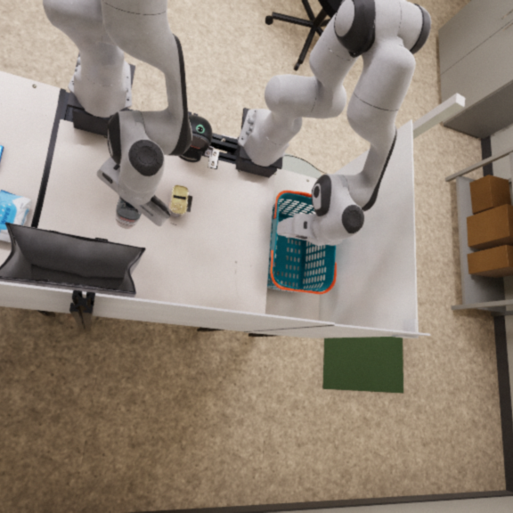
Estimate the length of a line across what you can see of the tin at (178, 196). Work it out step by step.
Real size ≈ 10.9 cm
Opposite edges: (177, 217), (180, 185)
Apparent size = √((180 − 177)² + (217 − 185)²) = 32 px
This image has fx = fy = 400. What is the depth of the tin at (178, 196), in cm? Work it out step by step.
Distance from the camera = focal length × real size ÷ apparent size = 400 × 10.9 ÷ 32 = 136.2 cm
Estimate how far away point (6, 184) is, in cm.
118.8
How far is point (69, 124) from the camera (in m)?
1.294
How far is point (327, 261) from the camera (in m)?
1.529
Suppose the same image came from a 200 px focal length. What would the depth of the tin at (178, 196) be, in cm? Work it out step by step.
Distance from the camera = focal length × real size ÷ apparent size = 200 × 10.9 ÷ 32 = 68.1 cm
